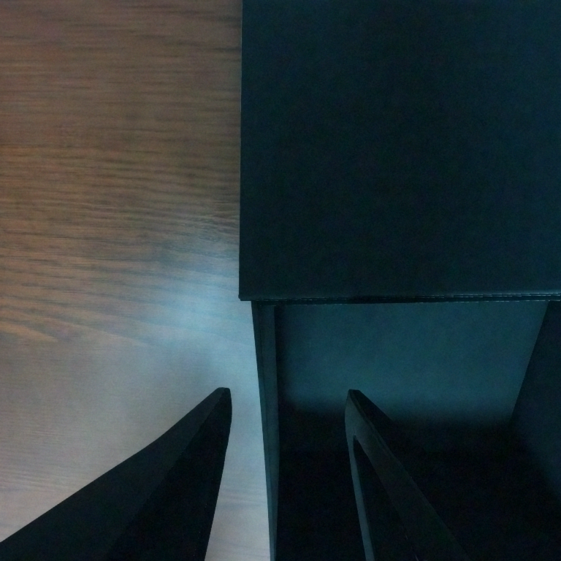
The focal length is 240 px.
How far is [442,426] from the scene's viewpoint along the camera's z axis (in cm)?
20.2

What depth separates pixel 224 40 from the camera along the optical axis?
0.133m

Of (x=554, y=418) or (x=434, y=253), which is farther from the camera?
(x=554, y=418)

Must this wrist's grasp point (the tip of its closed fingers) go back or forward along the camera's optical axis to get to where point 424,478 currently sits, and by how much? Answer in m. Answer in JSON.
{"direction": "back", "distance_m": 0.047}

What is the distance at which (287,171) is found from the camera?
95 millimetres

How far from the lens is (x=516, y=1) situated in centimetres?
10.2

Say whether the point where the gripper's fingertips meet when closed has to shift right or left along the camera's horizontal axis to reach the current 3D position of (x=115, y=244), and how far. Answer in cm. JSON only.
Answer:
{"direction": "left", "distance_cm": 11.8}

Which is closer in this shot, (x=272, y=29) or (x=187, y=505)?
(x=187, y=505)

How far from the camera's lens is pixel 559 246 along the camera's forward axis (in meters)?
0.085

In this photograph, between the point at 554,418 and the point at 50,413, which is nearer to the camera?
the point at 554,418

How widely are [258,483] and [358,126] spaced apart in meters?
0.300

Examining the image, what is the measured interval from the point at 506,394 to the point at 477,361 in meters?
0.042

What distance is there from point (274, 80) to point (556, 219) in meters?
0.120

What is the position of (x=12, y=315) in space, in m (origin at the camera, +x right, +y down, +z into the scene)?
(-0.211, 0.028, 0.190)

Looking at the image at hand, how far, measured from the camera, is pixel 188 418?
0.067 meters

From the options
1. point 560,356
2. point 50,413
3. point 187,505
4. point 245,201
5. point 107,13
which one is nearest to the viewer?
point 187,505

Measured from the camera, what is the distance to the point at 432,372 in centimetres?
18.6

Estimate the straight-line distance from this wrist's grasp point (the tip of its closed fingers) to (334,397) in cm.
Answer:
12.4

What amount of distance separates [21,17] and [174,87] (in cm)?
8.7

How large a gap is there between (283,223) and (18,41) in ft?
0.628

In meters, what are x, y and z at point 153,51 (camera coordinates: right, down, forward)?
(-0.071, -0.128, 0.135)

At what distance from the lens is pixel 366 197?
0.092m

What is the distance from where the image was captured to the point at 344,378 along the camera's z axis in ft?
0.627

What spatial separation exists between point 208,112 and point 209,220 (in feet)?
0.205

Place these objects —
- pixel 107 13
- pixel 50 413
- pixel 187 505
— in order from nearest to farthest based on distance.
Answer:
pixel 187 505
pixel 107 13
pixel 50 413

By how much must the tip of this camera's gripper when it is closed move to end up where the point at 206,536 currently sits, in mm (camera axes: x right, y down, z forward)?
(-23, 25, -26)

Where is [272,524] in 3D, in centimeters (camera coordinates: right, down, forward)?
(-0.5, 13.1, 13.0)
